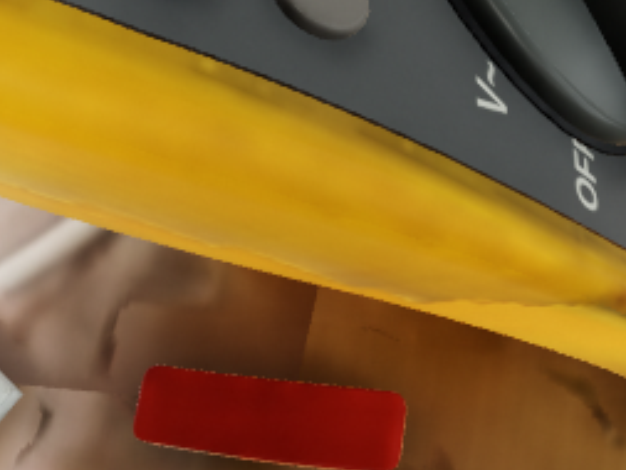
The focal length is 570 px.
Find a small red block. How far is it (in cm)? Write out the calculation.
Location: (270, 411)
Edge pixels: (136, 405), (402, 435)
Apparent size = √((402 − 136)² + (435 − 405)²) = 268 px
True size ≈ 5.3 cm
Depth = focal length × true size / apparent size = 570 × 5.3 / 268 = 11.3 cm
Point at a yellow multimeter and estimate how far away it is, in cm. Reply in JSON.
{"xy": [446, 63], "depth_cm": 4.4}
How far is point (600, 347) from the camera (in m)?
0.068
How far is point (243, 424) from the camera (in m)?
0.107
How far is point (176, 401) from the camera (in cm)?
11.1
